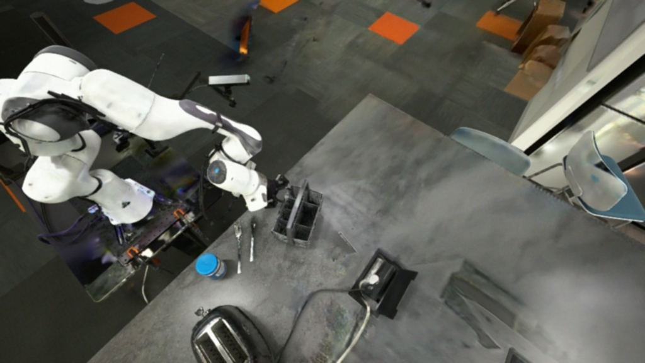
Length of the straight line joining the black outlet lid located at x=392, y=293 and the chair located at x=616, y=196? (in inches) Just the number. 59
Length of the straight line joining the dark grey cutlery basket located at x=303, y=205 and point x=363, y=235? (in inches) Just the number. 12
Length of the straight line joining point x=548, y=326 and point x=375, y=226? (in inches) Just the number. 29
Length of the straight line joining point x=547, y=316 and point x=313, y=217? (in inches) Just the number. 39
Length of the straight line joining point x=617, y=193 and point x=441, y=221? (in inches) Just the number. 45
Would you say point x=548, y=326 sits under 10 inches away from the camera? True or false? false
